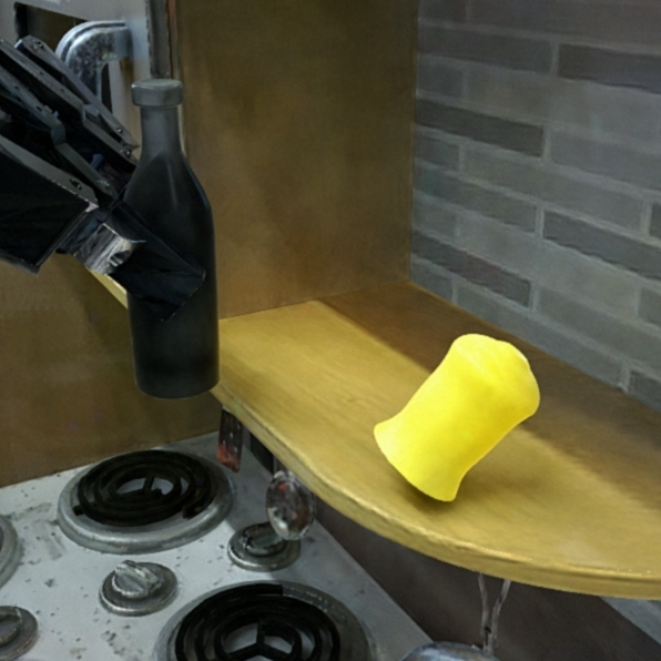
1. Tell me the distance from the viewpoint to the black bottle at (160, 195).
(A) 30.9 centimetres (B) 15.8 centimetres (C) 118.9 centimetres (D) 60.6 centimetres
A
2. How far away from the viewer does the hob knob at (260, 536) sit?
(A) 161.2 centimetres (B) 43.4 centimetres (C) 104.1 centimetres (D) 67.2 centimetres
D
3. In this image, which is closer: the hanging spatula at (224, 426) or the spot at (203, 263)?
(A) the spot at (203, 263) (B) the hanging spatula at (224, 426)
A
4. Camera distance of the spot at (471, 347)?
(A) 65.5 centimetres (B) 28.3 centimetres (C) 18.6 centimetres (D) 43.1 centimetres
B
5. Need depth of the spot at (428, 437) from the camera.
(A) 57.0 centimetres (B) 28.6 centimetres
B
